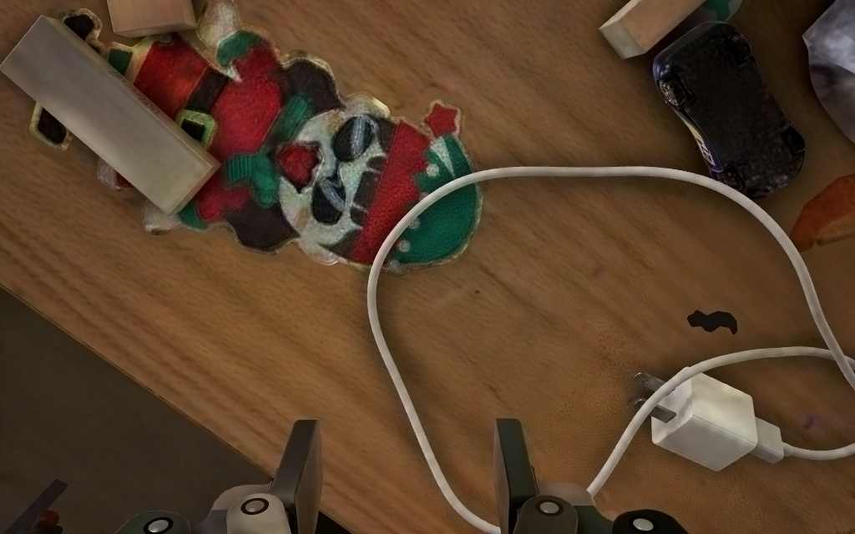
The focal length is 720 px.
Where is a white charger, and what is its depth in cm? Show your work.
Pixel: (720, 430)
Edges: (705, 466), (740, 390)
Size in pixels = sqrt((740 - 705)**2 + (466 - 390)**2) = 84 px
Actual size ~ 3.2 cm
Depth = focal length * actual size / size in pixels = 720 * 3.2 / 84 = 27.4 cm
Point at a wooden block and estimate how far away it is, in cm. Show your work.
Pixel: (134, 130)
Edges: (22, 38), (197, 191)
Size in pixels = sqrt((197 - 22)**2 + (191 - 38)**2) = 232 px
Actual size ~ 7.7 cm
Depth = focal length * actual size / size in pixels = 720 * 7.7 / 232 = 23.9 cm
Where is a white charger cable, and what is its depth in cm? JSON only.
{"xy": [615, 171], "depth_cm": 27.3}
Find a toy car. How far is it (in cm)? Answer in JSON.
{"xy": [720, 104], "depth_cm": 25.0}
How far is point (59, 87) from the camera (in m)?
0.25
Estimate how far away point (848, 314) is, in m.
0.29
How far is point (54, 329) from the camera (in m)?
1.24
